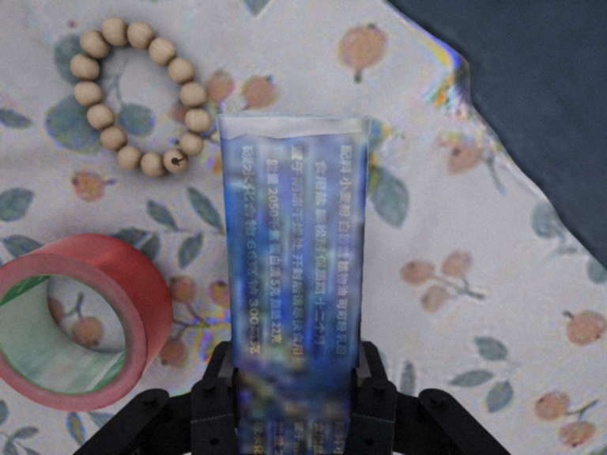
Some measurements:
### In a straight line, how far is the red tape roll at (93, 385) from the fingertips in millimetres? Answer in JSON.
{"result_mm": 149}

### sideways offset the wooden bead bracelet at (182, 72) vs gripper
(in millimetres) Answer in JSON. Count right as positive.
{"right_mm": -64}

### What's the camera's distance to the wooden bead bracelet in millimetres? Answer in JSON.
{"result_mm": 220}

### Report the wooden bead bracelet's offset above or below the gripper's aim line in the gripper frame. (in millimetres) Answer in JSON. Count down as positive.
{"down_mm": -126}

